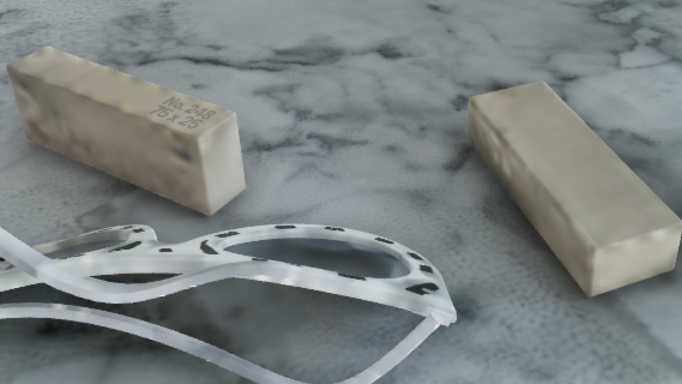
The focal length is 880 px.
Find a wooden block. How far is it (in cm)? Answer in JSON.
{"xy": [145, 132], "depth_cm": 23.2}
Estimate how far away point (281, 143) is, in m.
0.266
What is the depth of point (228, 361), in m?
0.185
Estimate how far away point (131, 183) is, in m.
0.248
